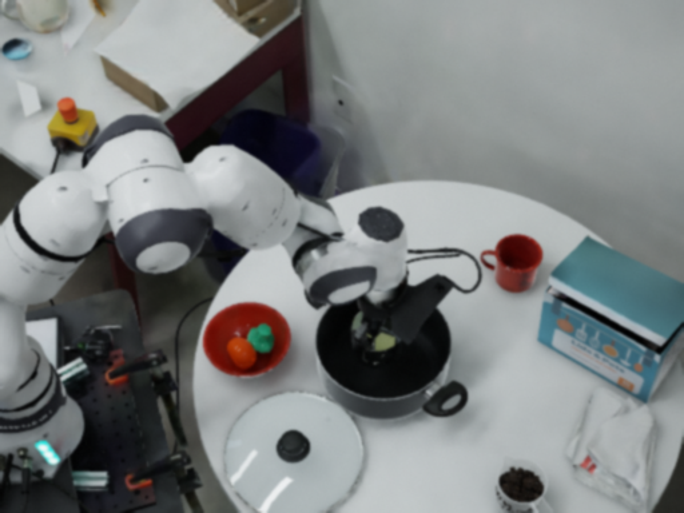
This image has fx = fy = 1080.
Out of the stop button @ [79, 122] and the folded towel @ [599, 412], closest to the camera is the folded towel.
